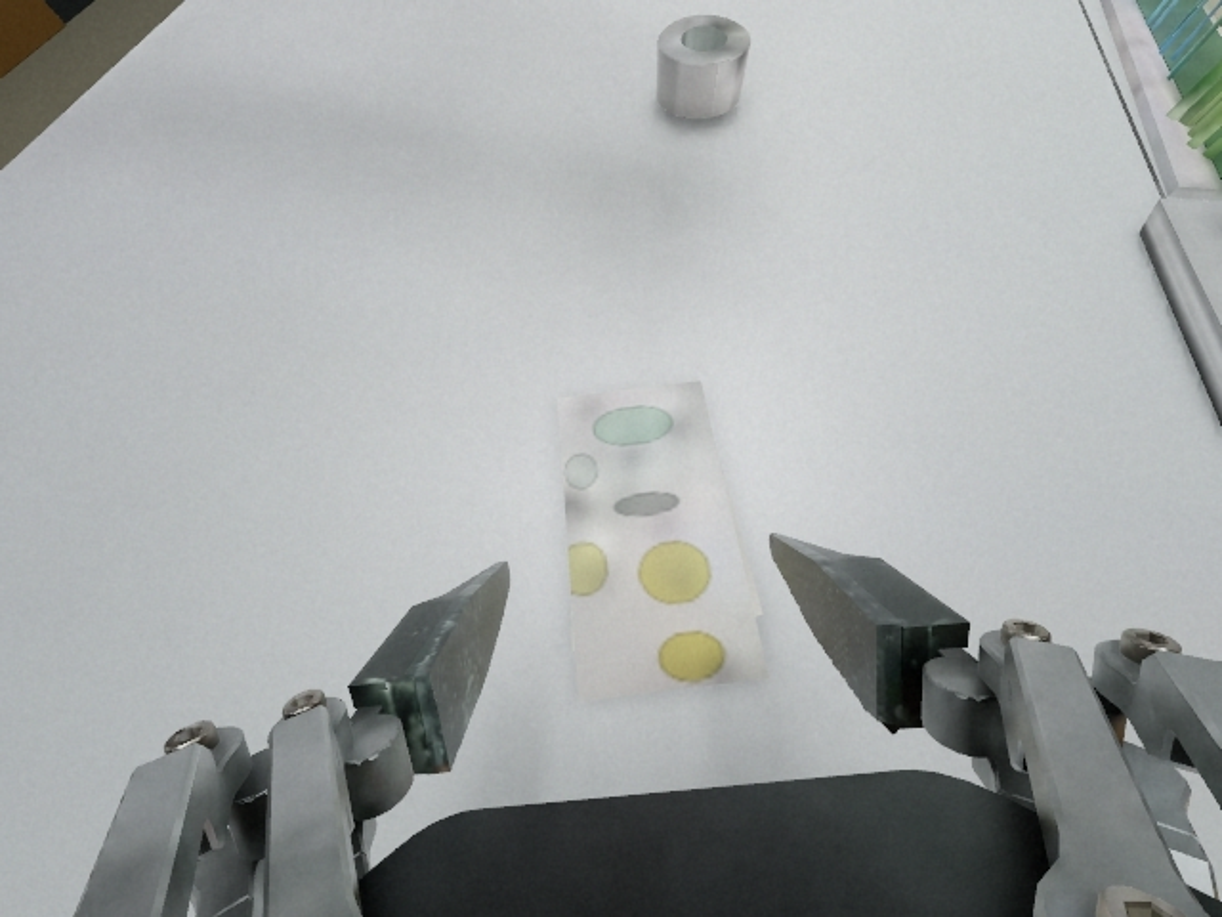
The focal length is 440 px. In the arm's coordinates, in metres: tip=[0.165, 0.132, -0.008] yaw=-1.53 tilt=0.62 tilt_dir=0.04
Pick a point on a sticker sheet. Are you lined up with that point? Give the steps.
Sticker sheet: at (627, 486)
Where the gripper would land, going straight down: (636, 575)
Offset right in the picture ≈ 0.000 m
Offset up in the picture ≈ 0.040 m
Picture right, in the arm's axes = (cos(yaw), sin(yaw)) = (cos(-1.53), sin(-1.53)) = (0.041, -0.999)
Picture up, in the arm's axes = (-sin(yaw), cos(yaw)) = (0.999, 0.041)
Move = offset right × picture right + offset up × picture up = 0.000 × (0.041, -0.999) + 0.040 × (0.999, 0.041) = (0.040, 0.002) m
Goal = tip + move = (0.165, 0.132) + (0.040, 0.002) = (0.205, 0.134) m
Distance to move = √(0.040² + 0.002²) = 0.040 m
Lined up (within 0.02 m)? 0.040 ≥ 0.02, so no
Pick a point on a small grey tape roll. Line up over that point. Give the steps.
Small grey tape roll: at (701, 81)
Where the gripper would land, going straight down: (636, 575)
Offset right in the picture ≈ 0.079 m
Offset up in the picture ≈ 0.316 m
Picture right, in the arm's axes = (cos(yaw), sin(yaw)) = (cos(-1.53), sin(-1.53)) = (0.041, -0.999)
Picture up, in the arm's axes = (-sin(yaw), cos(yaw)) = (0.999, 0.041)
Move = offset right × picture right + offset up × picture up = 0.079 × (0.041, -0.999) + 0.316 × (0.999, 0.041) = (0.319, -0.066) m
Goal = tip + move = (0.165, 0.132) + (0.319, -0.066) = (0.484, 0.066) m
Distance to move = √(0.319² + (-0.066)²) = 0.326 m
Lined up before the move (within 0.02 m)? 0.326 ≥ 0.02, so no
